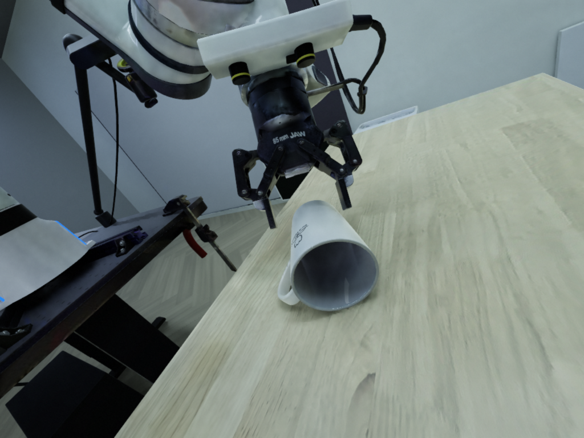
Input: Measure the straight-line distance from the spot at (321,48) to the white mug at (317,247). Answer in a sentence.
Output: It comes to 0.23 m.
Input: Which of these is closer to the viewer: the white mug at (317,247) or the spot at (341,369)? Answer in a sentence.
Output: The closer one is the spot at (341,369).
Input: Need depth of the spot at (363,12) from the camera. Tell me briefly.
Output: Roughly 1.27 m.
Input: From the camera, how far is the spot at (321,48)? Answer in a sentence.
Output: That's 0.22 m.
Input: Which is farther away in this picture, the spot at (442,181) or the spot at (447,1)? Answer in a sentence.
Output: The spot at (447,1) is farther.
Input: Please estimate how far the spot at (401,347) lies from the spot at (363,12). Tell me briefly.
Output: approx 1.70 m
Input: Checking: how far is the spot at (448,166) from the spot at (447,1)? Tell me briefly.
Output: Around 1.37 m, point to point.
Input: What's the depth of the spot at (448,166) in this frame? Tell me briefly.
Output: About 0.36 m from the camera.
